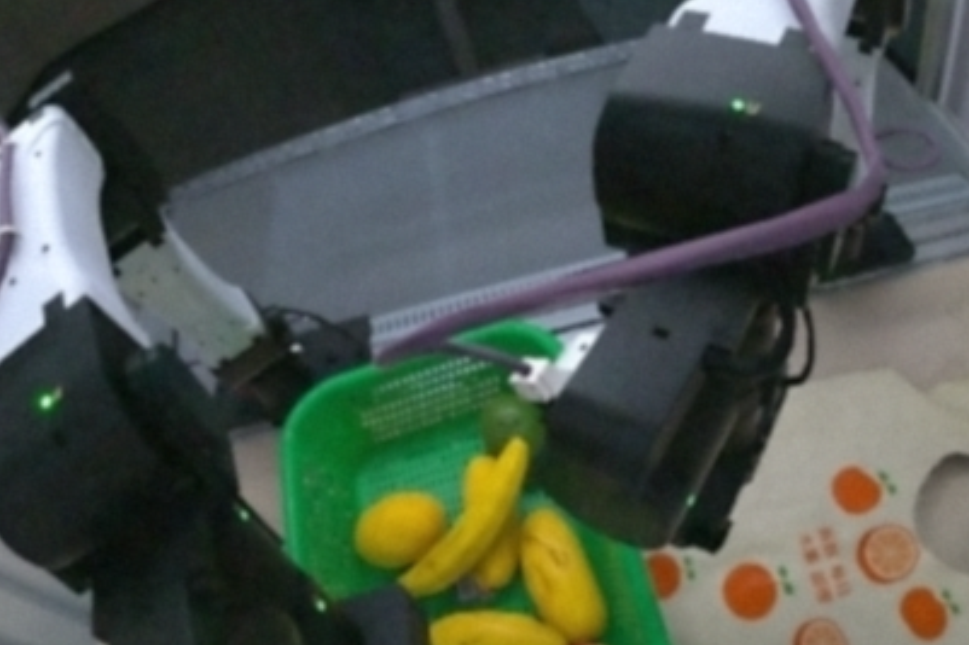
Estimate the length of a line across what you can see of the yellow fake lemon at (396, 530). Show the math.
Actual size ≈ 7.5 cm
Edges: (358, 530), (444, 530)
Apparent size = 444 − 358 = 86 px
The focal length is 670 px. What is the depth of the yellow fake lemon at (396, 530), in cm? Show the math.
Depth = focal length × actual size ÷ apparent size = 670 × 7.5 ÷ 86 = 58.4 cm
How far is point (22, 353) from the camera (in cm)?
19.8
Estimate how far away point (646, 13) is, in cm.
107.4
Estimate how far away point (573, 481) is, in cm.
21.8
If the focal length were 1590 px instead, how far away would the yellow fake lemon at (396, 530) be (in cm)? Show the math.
Depth = focal length × actual size ÷ apparent size = 1590 × 7.5 ÷ 86 = 138.7 cm
